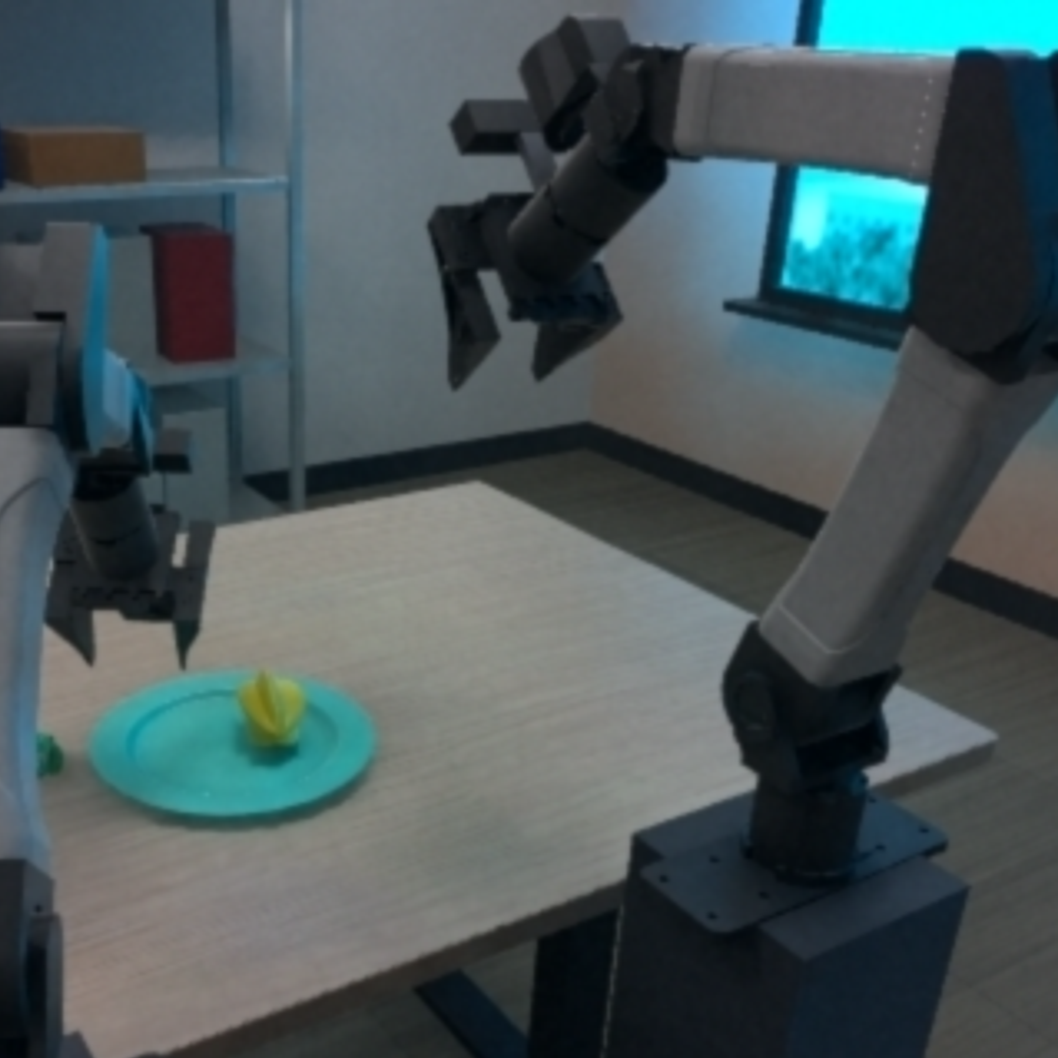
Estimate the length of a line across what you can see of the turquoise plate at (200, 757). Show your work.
True span: about 24.4 cm
Opposite edges: (90, 744), (374, 744)
Span in pixels = 374 - 90 = 284 px
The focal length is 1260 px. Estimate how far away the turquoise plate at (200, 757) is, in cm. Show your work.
Distance from the camera = focal length * true span / span in pixels = 1260 * 24.4 / 284 = 108.3 cm
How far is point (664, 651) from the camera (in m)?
1.293
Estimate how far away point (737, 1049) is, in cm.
74.7
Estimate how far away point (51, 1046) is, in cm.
50.6
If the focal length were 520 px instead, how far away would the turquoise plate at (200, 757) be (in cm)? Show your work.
Distance from the camera = focal length * true span / span in pixels = 520 * 24.4 / 284 = 44.7 cm
